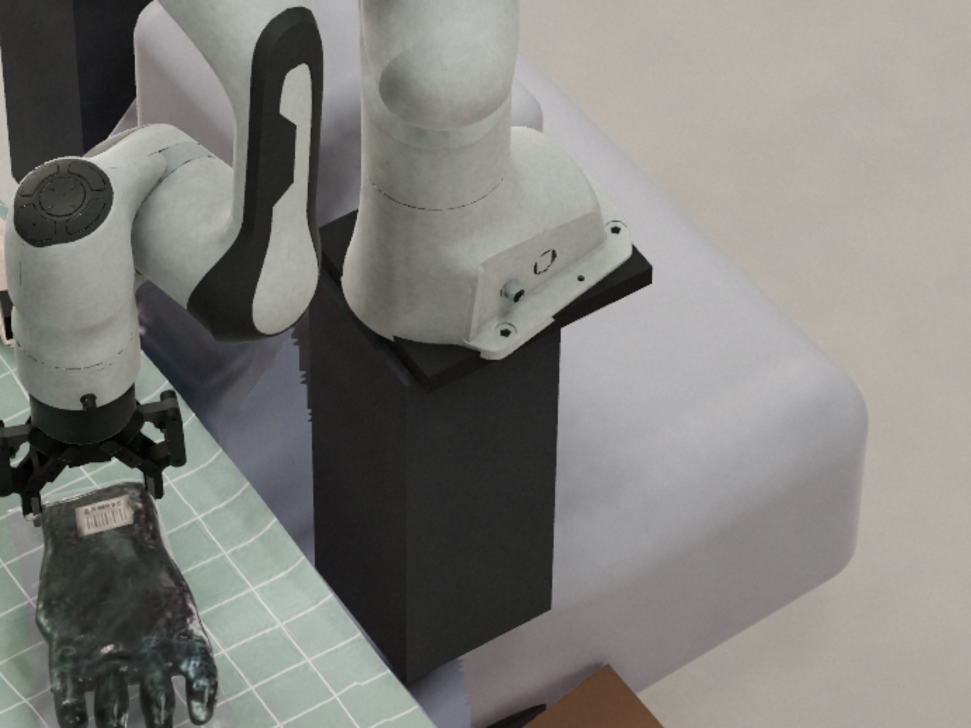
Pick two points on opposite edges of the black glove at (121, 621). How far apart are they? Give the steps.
True span ≈ 12.0 cm
Edges: (31, 645), (195, 603)
Span in pixels = √((195 − 31)² + (645 − 603)²) = 169 px
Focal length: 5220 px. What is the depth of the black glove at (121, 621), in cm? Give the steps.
Depth = focal length × true span / span in pixels = 5220 × 12.0 / 169 = 370.7 cm
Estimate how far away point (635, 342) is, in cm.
444.1
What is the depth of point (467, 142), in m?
3.78
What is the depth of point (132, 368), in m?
3.64
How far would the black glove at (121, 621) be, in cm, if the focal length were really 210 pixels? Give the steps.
Depth = focal length × true span / span in pixels = 210 × 12.0 / 169 = 14.9 cm
